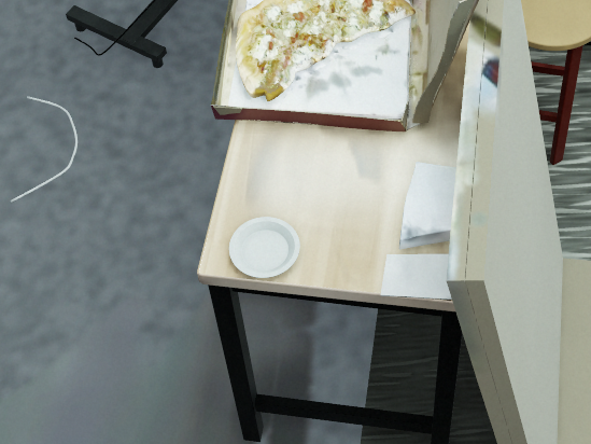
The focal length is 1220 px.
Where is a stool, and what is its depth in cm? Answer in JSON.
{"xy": [556, 8], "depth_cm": 345.7}
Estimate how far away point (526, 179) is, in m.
2.835
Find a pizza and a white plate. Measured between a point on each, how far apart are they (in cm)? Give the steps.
Pizza: at (326, 21), depth ~ 298.8 cm
White plate: at (249, 248), depth ~ 265.3 cm
Offset across the image ~ 56.8 cm
Depth offset = 298.8 - 265.3 = 33.5 cm
Total distance = sqrt(offset across the image**2 + depth offset**2) = sqrt(56.8**2 + 33.5**2) = 65.9 cm
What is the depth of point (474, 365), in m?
2.430
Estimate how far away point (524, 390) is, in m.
2.692
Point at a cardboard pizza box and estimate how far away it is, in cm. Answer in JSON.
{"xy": [438, 21], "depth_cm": 287.6}
